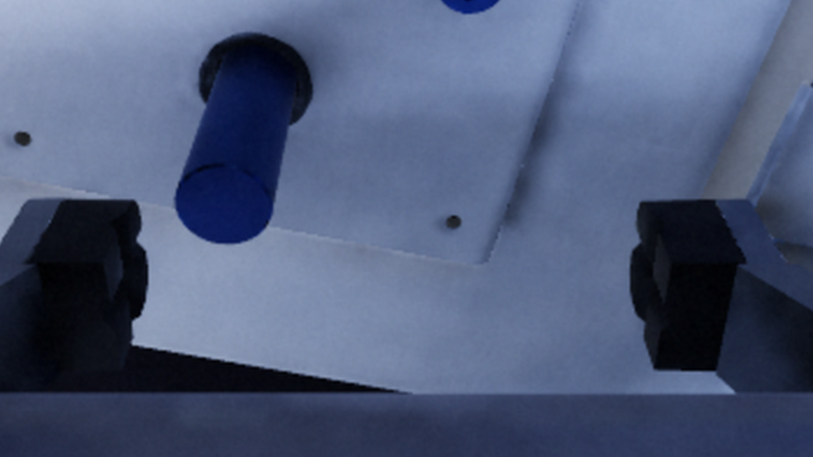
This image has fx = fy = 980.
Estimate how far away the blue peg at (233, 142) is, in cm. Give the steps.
Real span ≈ 1.5 cm
Edges: (197, 131), (282, 159)
Span in the image = √((282 - 197)² + (159 - 131)²) = 89 px
Depth = focal length · real span / span in the image = 980 · 1.5 / 89 = 16.5 cm
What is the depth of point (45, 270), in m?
0.123
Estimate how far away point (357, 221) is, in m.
0.208
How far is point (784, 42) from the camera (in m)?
0.193
